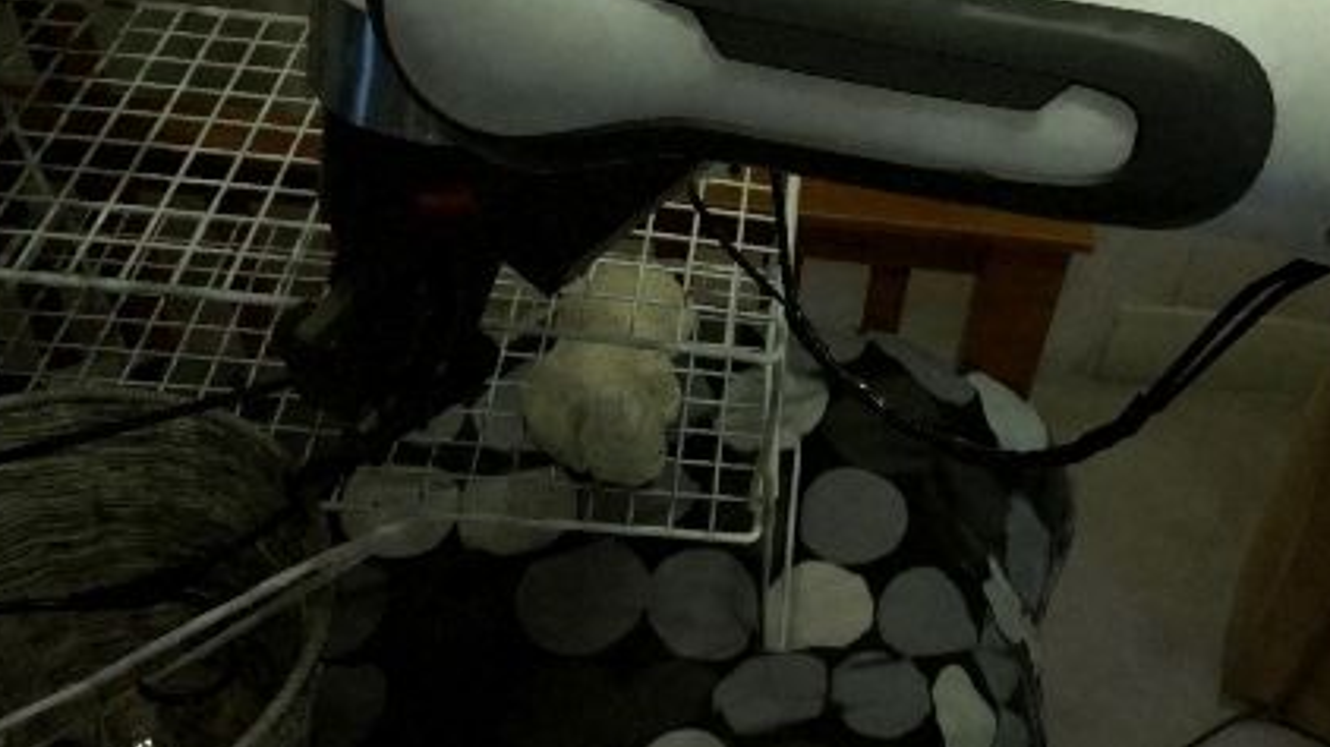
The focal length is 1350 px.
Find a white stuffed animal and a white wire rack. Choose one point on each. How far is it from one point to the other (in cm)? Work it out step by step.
White stuffed animal: pixel (600, 408), depth ≈ 85.7 cm
White wire rack: pixel (496, 518), depth ≈ 87.4 cm
Gap in the image plane ≈ 10.1 cm
Depth gap = 87.4 - 85.7 = 1.7 cm
Distance = √(gap in the image plane² + depth gap²) = √(10.1² + 1.7²) = 10.2 cm
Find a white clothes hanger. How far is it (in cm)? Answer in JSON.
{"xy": [382, 537], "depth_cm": 62.0}
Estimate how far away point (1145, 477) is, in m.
2.264
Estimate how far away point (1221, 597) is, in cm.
209.6
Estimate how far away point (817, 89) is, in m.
0.363
